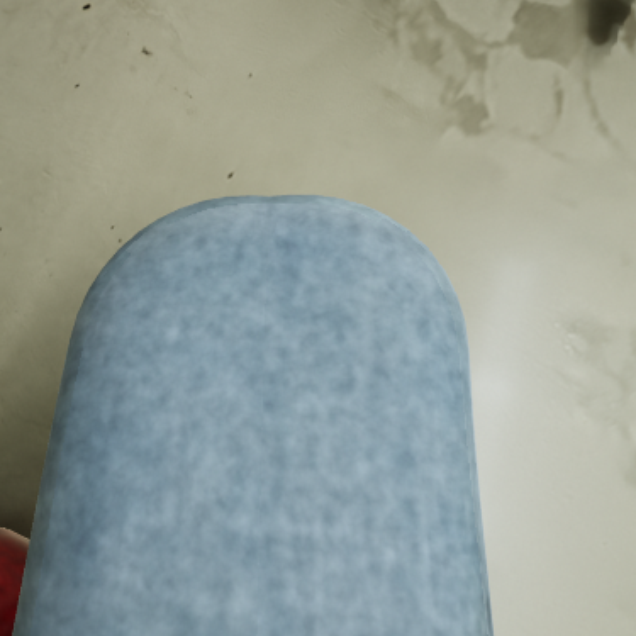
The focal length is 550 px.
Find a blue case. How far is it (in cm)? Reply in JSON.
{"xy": [302, 472], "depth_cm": 6.7}
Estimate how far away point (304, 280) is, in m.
0.078
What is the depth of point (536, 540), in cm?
16.8
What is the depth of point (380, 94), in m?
0.201
